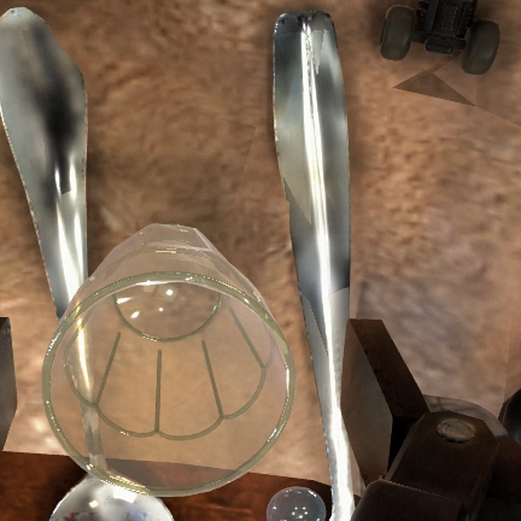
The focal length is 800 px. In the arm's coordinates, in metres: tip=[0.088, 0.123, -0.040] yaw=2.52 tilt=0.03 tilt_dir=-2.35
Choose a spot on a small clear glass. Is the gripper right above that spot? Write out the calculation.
Small clear glass: pixel (169, 393)
Where the gripper would land: (176, 268)
Offset right in the picture ≈ -0.001 m
Offset up in the picture ≈ -0.024 m
Picture right, in the arm's axes = (cos(yaw), sin(yaw)) = (cos(2.52), sin(2.52)) = (-0.813, 0.582)
Picture up, in the arm's axes = (-sin(yaw), cos(yaw)) = (-0.582, -0.813)
Move = offset right × picture right + offset up × picture up = -0.001 × (-0.813, 0.582) + (-0.024) × (-0.582, -0.813) = (0.015, 0.019) m
Goal = tip + move = (0.088, 0.123) + (0.015, 0.019) = (0.103, 0.142) m
Length of the move = √(0.015² + 0.019²) = 0.024 m
Lined up (within 0.02 m)? 0.024 ≥ 0.02, so no
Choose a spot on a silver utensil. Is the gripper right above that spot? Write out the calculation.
Silver utensil: pixel (314, 241)
Where the gripper would land: (176, 268)
Offset right in the picture ≈ 0.037 m
Offset up in the picture ≈ 0.007 m
Picture right, in the arm's axes = (cos(yaw), sin(yaw)) = (cos(2.52), sin(2.52)) = (-0.813, 0.582)
Picture up, in the arm's axes = (-sin(yaw), cos(yaw)) = (-0.582, -0.813)
Move = offset right × picture right + offset up × picture up = 0.037 × (-0.813, 0.582) + 0.007 × (-0.582, -0.813) = (-0.034, 0.016) m
Goal = tip + move = (0.088, 0.123) + (-0.034, 0.016) = (0.054, 0.139) m
Length of the move = √((-0.034)² + 0.016²) = 0.038 m
Lined up (within 0.02 m)? 0.038 ≥ 0.02, so no
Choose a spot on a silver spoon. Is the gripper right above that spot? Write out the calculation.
Silver spoon: pixel (52, 133)
Where the gripper would land: (176, 268)
Offset right in the picture ≈ -0.030 m
Offset up in the picture ≈ 0.036 m
Picture right, in the arm's axes = (cos(yaw), sin(yaw)) = (cos(2.52), sin(2.52)) = (-0.813, 0.582)
Picture up, in the arm's axes = (-sin(yaw), cos(yaw)) = (-0.582, -0.813)
Move = offset right × picture right + offset up × picture up = -0.030 × (-0.813, 0.582) + 0.036 × (-0.582, -0.813) = (0.003, -0.047) m
Goal = tip + move = (0.088, 0.123) + (0.003, -0.047) = (0.091, 0.076) m
Length of the move = √(0.003² + (-0.047)²) = 0.047 m
Lined up (within 0.02 m)? 0.047 ≥ 0.02, so no
